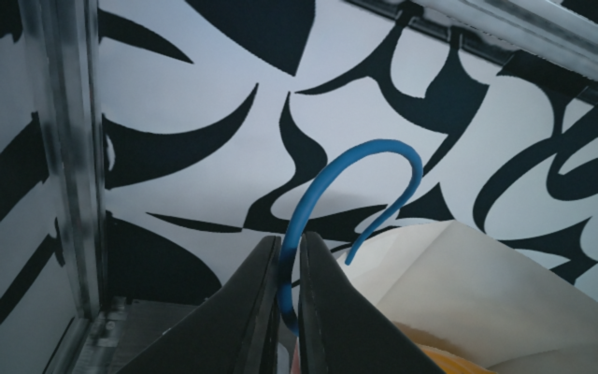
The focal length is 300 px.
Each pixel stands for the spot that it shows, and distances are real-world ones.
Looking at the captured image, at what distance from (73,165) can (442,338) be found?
409mm

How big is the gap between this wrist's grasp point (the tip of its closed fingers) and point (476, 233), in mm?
188

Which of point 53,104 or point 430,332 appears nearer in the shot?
point 53,104

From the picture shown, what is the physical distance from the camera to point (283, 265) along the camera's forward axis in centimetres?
7.3

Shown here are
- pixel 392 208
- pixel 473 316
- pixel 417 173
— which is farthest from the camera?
pixel 473 316

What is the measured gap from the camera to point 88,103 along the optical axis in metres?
0.22

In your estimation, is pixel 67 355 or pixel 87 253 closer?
pixel 87 253

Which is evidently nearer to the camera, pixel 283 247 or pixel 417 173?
pixel 283 247

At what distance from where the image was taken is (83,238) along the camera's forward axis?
297 mm

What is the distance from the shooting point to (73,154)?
237 mm

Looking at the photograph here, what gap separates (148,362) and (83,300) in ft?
1.43

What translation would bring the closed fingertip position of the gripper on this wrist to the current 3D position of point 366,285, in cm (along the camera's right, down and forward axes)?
(6.0, 6.4, 16.4)

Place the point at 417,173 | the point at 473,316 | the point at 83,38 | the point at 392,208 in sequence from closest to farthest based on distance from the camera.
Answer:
the point at 417,173, the point at 392,208, the point at 83,38, the point at 473,316

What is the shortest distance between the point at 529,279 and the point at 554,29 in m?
0.18

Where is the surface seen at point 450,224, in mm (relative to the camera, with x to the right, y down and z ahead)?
(114, 29, 229)

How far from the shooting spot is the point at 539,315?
0.25 meters

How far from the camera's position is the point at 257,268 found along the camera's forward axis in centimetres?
6.5

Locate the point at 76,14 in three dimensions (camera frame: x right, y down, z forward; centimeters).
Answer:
(-13.1, -10.1, 17.8)

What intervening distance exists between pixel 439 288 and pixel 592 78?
0.679 feet

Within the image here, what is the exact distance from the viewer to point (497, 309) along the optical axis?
27.1 cm

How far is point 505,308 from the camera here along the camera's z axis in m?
0.27

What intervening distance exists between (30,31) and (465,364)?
41.6 cm

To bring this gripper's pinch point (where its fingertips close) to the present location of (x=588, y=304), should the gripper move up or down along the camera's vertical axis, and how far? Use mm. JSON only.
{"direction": "down", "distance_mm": 61}

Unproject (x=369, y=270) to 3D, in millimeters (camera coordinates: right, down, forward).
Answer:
(55, 65, 235)

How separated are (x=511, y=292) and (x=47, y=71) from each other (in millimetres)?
376

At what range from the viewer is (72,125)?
0.22m

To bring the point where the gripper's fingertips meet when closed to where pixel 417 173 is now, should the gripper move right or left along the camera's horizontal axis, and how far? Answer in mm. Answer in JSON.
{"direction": "right", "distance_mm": 46}
